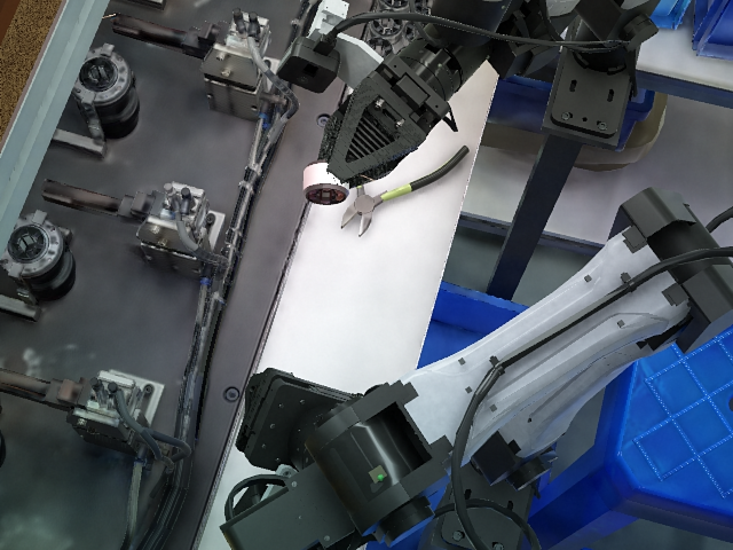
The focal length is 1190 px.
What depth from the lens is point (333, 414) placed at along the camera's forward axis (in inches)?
28.62

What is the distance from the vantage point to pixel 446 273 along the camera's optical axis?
2.059 m

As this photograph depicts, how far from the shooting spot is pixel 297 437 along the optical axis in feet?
2.791

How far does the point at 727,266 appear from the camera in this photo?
761mm

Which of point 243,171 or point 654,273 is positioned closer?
point 654,273

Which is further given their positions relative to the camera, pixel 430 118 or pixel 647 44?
pixel 647 44

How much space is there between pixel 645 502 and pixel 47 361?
78.2 centimetres

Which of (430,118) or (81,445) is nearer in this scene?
(430,118)

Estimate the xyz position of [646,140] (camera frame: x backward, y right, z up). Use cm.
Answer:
(-187.4, 44.2, 21.3)

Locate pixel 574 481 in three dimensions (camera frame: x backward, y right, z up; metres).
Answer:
(-1.626, 0.285, -0.283)

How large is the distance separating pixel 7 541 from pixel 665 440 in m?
0.827

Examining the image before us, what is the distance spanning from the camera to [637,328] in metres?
0.715

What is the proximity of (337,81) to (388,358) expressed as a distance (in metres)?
0.300

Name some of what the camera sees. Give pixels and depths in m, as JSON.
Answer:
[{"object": "green handled side cutters", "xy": [367, 204], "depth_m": 1.201}]

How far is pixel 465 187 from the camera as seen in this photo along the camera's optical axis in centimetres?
122.3

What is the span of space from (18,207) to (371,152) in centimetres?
50.5

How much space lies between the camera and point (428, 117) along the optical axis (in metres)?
0.935

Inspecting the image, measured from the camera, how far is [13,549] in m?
1.072
